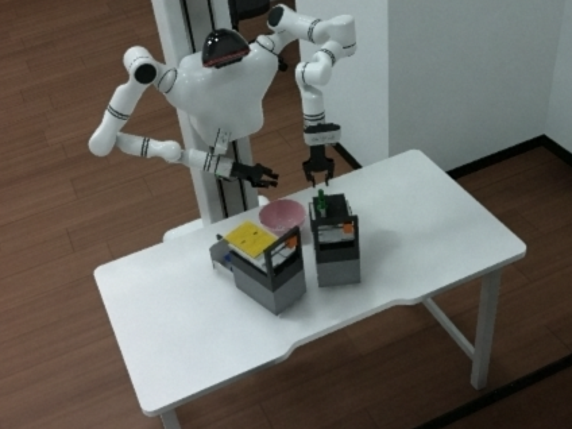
How far would I have to move to get from the point at (147, 234) to the machine at (279, 282) in a straight line? A rough figure will do. Don't use digits.
Answer: one hundred sixty-five centimetres
Which of these two is further from the camera: the machine at (279, 282), the point at (391, 408)?
Answer: the point at (391, 408)
Quick one: depth of the point at (62, 370)? A rough figure will do. Don't use digits.
Answer: two hundred ninety centimetres
Which of the point at (201, 186) and the point at (346, 320) is the camera farther from?
Answer: the point at (201, 186)
Estimate depth: the point at (147, 355). A rough figure will do. Don't use digits.
Answer: one hundred ninety-eight centimetres
Identify whichever of the point at (147, 234) and the point at (209, 161) lies farther from the camera.
Answer: the point at (147, 234)
If I drew a straight line from the point at (201, 186) to the point at (147, 355), how long would it be? A rough figure will do. Don't use digits.
Answer: seventy-nine centimetres
